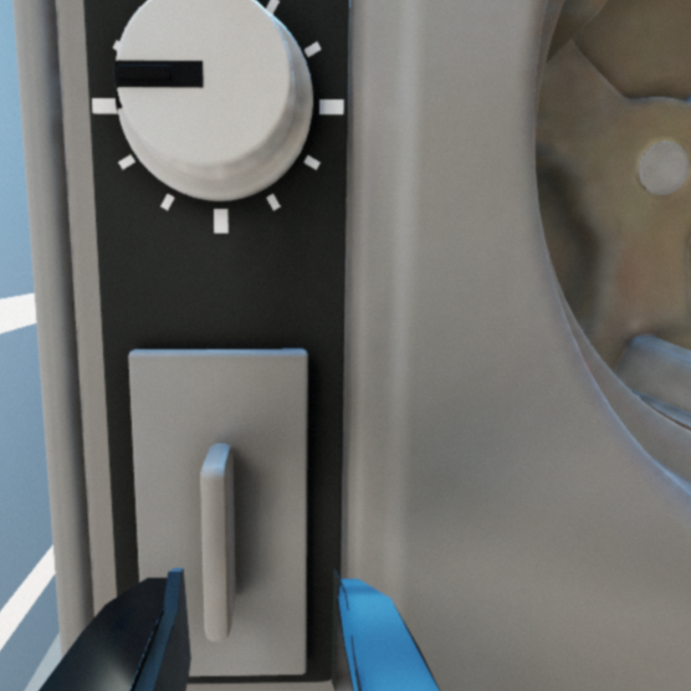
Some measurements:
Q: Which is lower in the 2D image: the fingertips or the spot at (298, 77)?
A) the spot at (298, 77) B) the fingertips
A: B) the fingertips
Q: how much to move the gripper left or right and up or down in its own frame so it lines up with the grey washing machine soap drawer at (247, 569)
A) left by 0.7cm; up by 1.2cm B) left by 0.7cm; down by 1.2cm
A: B) left by 0.7cm; down by 1.2cm
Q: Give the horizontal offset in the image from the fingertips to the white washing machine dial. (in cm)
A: Left by 1.6cm
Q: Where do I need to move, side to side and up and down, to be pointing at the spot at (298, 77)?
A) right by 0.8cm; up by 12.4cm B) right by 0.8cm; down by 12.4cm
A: A) right by 0.8cm; up by 12.4cm
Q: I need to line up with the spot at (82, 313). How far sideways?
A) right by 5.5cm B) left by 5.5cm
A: B) left by 5.5cm
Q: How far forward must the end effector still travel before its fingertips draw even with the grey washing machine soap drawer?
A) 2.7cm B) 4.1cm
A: A) 2.7cm
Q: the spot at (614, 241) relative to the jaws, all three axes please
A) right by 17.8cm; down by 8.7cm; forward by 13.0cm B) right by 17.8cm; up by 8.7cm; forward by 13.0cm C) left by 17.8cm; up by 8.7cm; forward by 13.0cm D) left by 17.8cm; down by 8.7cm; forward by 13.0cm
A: B) right by 17.8cm; up by 8.7cm; forward by 13.0cm
